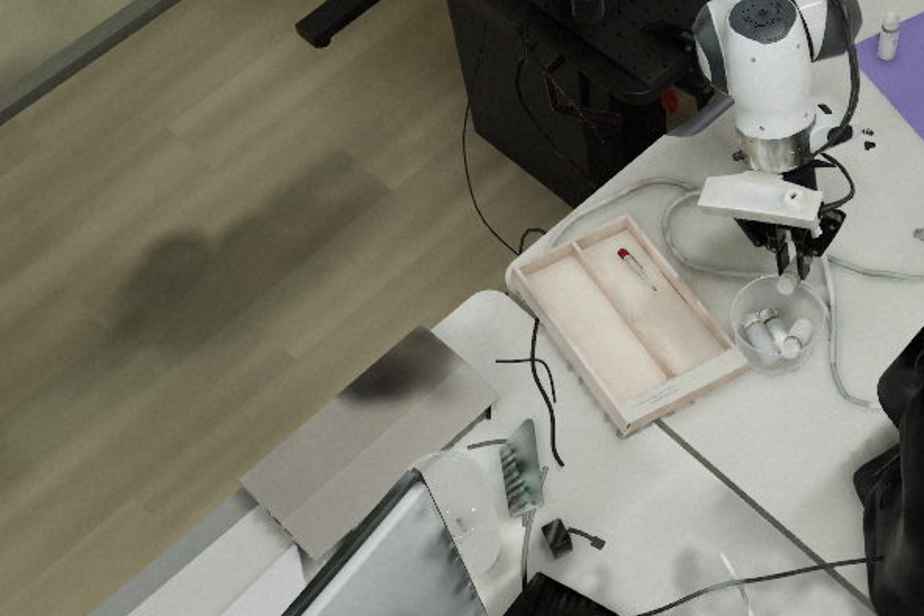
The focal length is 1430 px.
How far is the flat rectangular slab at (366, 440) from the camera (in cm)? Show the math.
Real size ≈ 30.4 cm
Opposite edges: (277, 521), (460, 356)
Apparent size = √((460 - 277)² + (521 - 356)²) = 246 px
Depth = focal length · real size / apparent size = 1430 · 30.4 / 246 = 176.7 cm
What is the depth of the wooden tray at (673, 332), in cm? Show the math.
Real size ≈ 18.8 cm
Opposite edges: (570, 362), (683, 280)
Apparent size = √((683 - 570)² + (362 - 280)²) = 140 px
Depth = focal length · real size / apparent size = 1430 · 18.8 / 140 = 192.0 cm
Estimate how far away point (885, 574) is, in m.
1.534
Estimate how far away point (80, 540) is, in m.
2.598
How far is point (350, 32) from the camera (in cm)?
316.4
